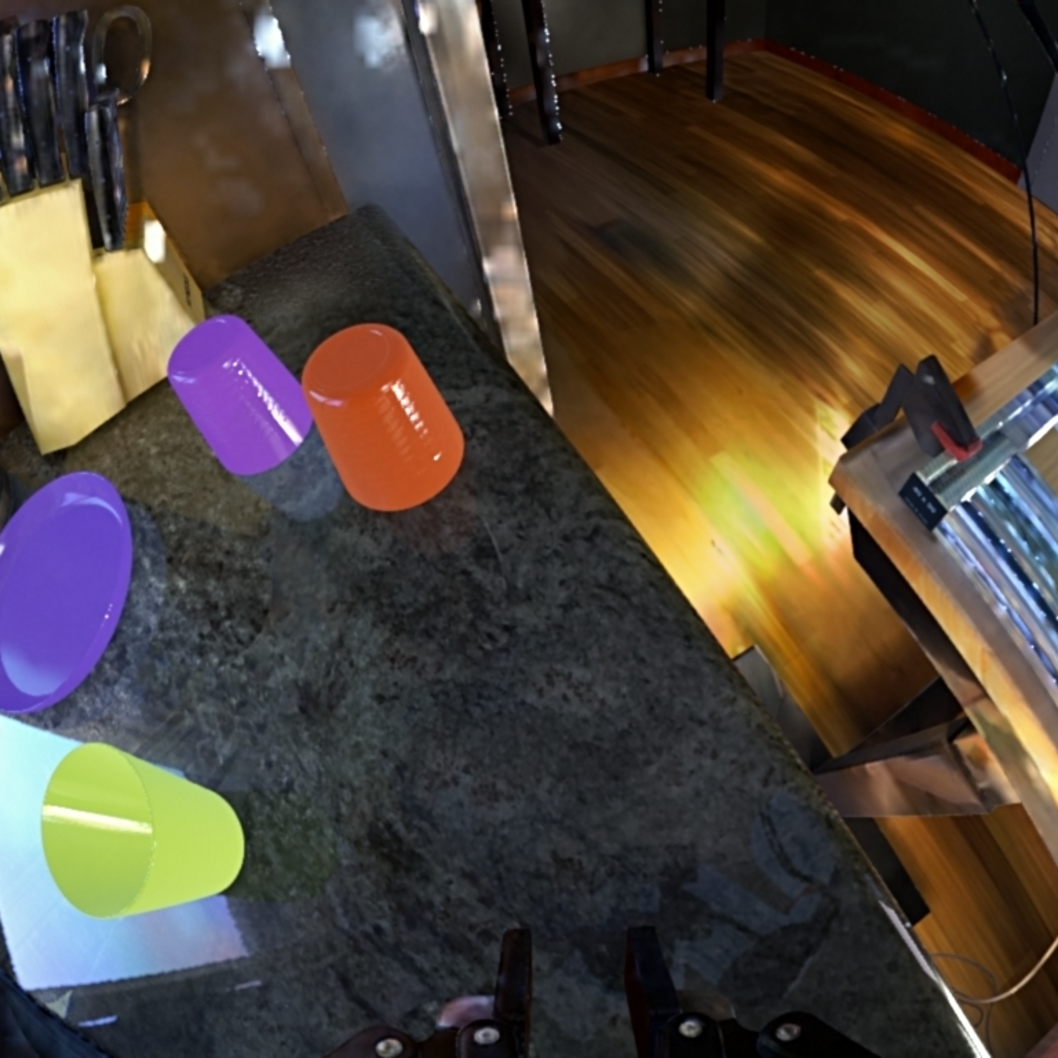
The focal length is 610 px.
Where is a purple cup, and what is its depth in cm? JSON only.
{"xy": [234, 385], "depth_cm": 30.9}
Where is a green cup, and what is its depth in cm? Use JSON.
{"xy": [130, 836], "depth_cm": 22.9}
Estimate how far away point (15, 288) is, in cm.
28.4
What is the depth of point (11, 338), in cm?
30.6
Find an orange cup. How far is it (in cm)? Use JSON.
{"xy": [383, 393], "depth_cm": 27.1}
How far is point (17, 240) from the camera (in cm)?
26.2
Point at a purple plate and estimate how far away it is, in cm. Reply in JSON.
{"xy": [51, 641], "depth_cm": 31.9}
